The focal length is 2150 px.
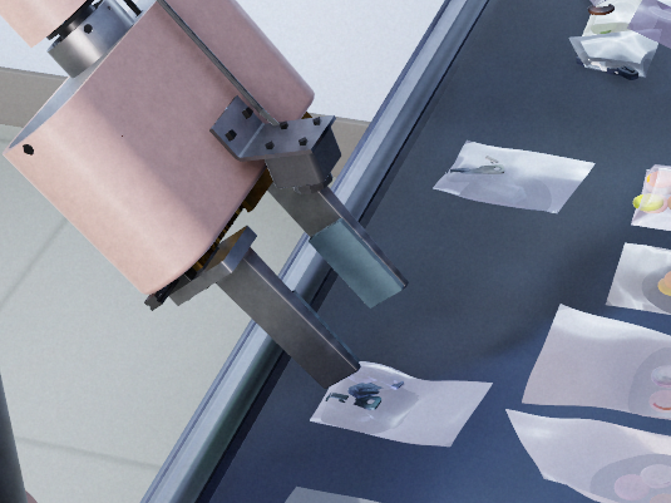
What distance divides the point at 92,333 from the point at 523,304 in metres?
1.887

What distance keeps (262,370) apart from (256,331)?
57 millimetres

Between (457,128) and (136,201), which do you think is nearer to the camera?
(136,201)

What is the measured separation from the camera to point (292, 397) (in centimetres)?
97.9

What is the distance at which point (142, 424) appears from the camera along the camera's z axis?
2709mm

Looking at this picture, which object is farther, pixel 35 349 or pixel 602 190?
pixel 35 349

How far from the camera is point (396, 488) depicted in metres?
0.927

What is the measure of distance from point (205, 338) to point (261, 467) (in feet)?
6.235

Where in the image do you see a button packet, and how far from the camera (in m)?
(588, 459), 0.921 m

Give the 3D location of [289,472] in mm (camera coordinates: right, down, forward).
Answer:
(-20, 96, 939)

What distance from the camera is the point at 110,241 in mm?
866

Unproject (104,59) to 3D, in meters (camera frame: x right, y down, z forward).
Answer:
(-0.093, -0.077, 0.869)

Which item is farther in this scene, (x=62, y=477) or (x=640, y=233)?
(x=62, y=477)

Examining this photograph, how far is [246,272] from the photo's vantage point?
35.39 inches

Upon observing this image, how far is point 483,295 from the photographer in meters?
1.029

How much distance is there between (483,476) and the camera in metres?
0.929

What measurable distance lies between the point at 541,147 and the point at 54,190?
0.345 metres

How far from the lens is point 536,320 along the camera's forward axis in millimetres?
1011
